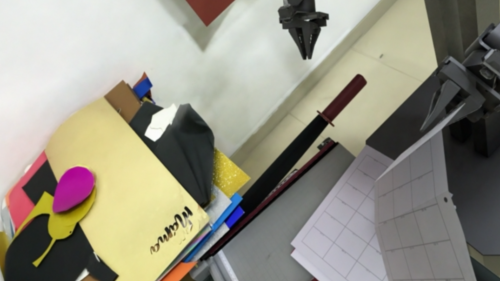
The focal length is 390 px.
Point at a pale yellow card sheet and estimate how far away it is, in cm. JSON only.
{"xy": [144, 217], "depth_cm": 93.1}
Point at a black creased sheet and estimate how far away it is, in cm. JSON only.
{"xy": [192, 145], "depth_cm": 98.7}
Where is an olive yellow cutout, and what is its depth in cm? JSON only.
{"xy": [67, 221], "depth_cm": 101.3}
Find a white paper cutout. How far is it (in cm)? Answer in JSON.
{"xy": [156, 127], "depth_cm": 110.9}
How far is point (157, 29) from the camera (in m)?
1.45
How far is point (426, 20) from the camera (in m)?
2.08
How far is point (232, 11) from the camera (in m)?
1.62
